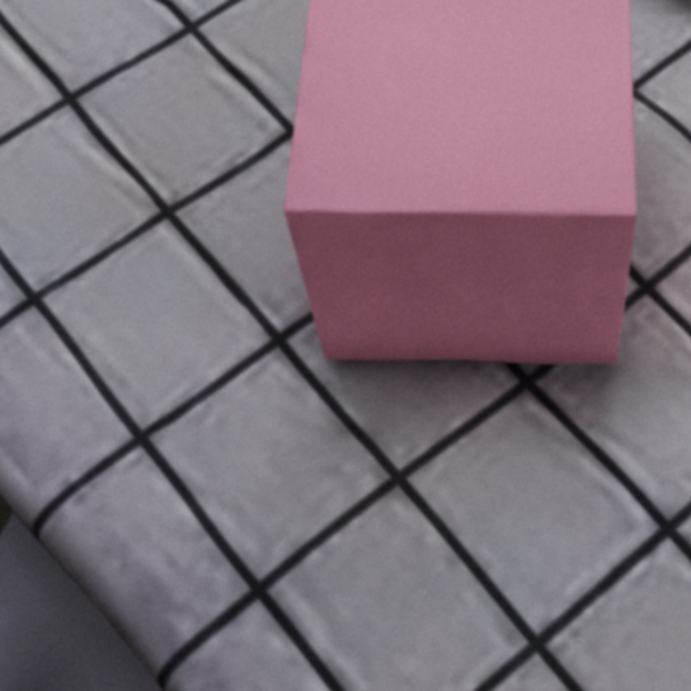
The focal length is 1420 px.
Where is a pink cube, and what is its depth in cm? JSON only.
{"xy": [424, 150], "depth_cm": 28.6}
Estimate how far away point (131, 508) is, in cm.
31.6
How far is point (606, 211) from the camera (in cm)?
27.9
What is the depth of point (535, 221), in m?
0.28
